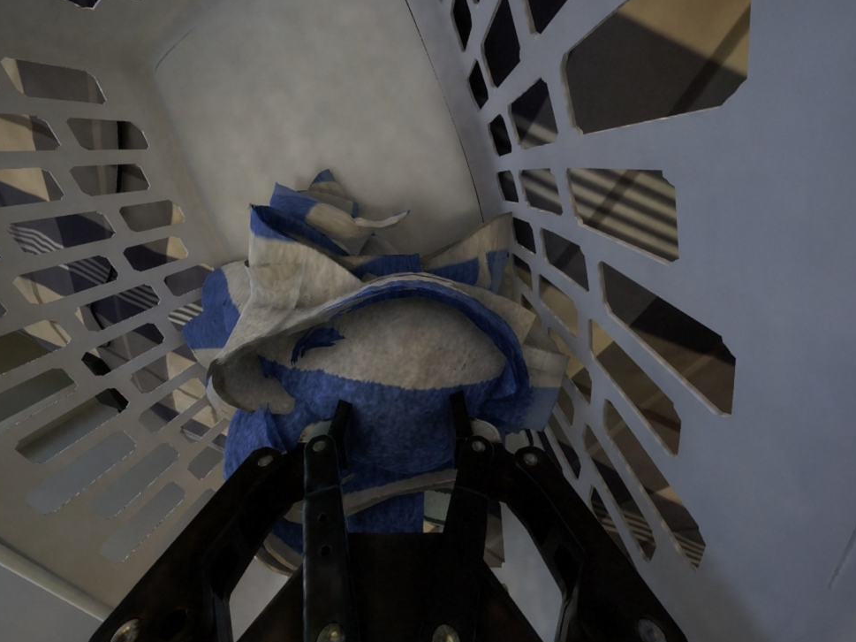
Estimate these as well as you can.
Query: From the fingertips, how far forward (along the gripper axis) is point column 712, row 343?
Result: 8.4 centimeters.
Query: From the fingertips, how far forward (along the gripper axis) is point column 356, row 4?
Result: 17.2 centimeters.
Query: From the fingertips, how far forward (along the gripper axis) is the white laundry basket at column 228, row 74?
Result: 19.9 centimeters.
Query: From the fingertips, how far forward (along the gripper axis) is point column 276, row 351?
Result: 0.7 centimeters.
Query: How far apart sideways are the gripper tips and point column 276, row 351, and in what direction?
Result: Left 6.7 centimeters.
